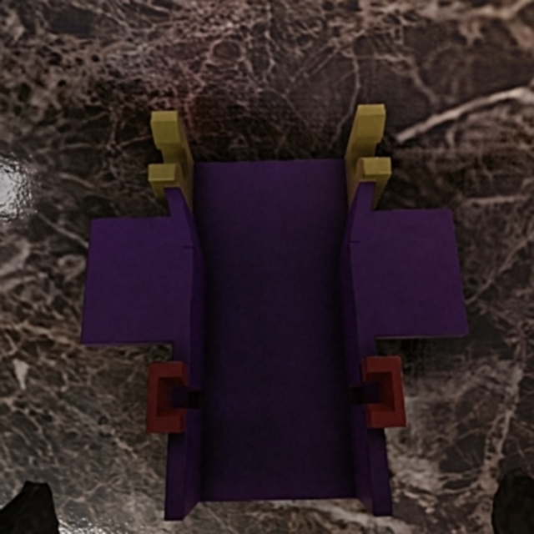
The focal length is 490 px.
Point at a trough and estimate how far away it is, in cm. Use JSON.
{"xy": [310, 294], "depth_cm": 13.4}
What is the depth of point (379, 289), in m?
0.112
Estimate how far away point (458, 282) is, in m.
0.112
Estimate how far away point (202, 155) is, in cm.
15.1
